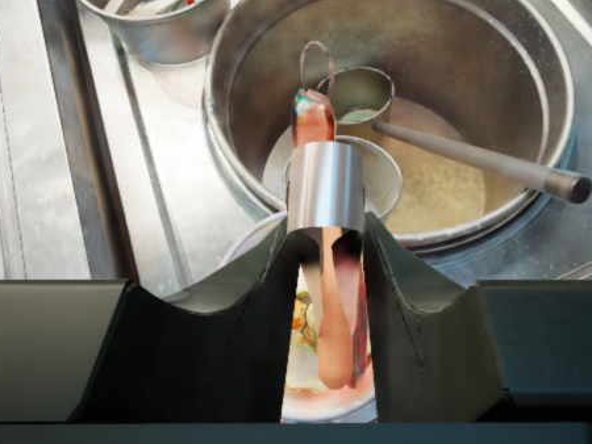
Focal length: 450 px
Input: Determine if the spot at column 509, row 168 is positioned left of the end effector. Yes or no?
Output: No
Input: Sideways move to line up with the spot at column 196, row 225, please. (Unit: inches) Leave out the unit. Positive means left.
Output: +6.0
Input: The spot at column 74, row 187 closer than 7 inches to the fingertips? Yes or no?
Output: No
